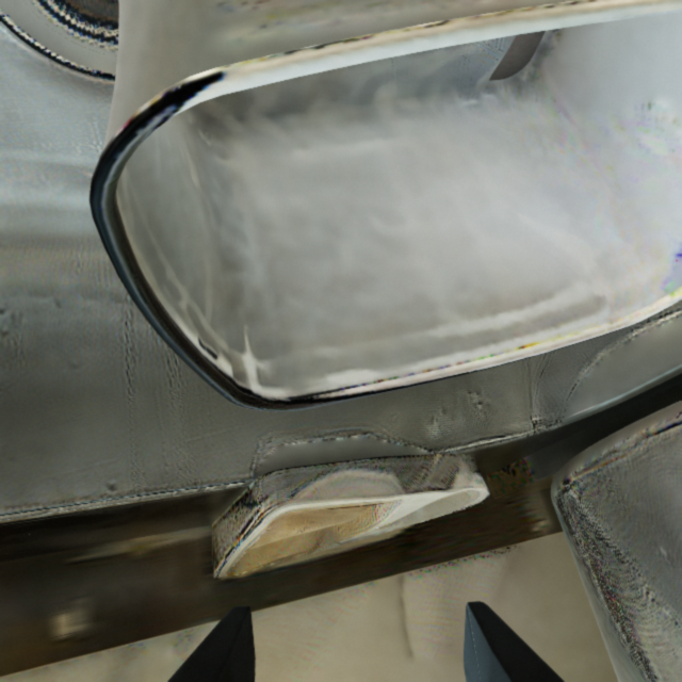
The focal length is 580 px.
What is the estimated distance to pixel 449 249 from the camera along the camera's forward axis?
228mm

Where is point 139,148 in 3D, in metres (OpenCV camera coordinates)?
(-0.045, -0.043, 0.128)

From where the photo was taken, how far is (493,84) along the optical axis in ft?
0.857

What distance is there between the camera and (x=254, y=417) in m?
0.318

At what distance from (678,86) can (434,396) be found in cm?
22.8

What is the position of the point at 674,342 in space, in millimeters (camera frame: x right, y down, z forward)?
(178, 1, 310)

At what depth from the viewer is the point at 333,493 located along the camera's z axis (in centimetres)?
29.2

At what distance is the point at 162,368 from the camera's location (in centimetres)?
30.7

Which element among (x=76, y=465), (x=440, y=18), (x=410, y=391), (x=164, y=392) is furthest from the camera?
(x=410, y=391)

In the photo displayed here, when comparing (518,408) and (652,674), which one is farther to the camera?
(518,408)

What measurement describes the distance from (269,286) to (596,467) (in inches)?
7.72

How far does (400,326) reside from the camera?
213 millimetres

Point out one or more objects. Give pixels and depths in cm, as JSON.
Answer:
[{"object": "white soap holder", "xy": [403, 489], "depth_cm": 30.8}]

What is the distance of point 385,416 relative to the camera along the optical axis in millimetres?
355

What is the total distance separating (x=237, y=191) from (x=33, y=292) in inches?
4.80

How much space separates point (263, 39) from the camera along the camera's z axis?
90mm

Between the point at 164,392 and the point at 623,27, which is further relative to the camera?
the point at 164,392

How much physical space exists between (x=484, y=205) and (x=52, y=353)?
0.705ft
